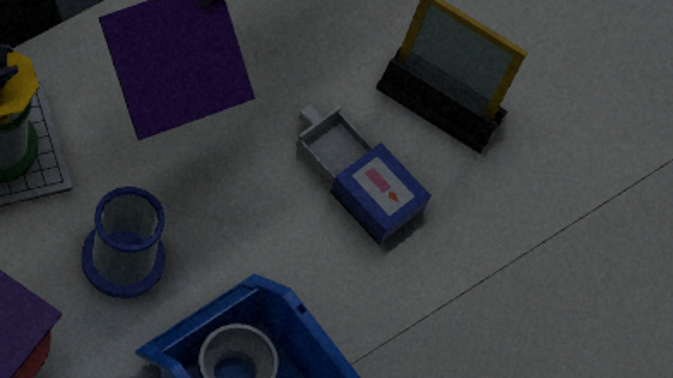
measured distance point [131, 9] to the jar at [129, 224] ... 0.7 feet
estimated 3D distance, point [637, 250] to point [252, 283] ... 1.2 feet
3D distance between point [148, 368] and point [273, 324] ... 0.4 feet
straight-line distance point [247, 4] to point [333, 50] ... 0.3 feet
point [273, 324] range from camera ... 5.0 feet
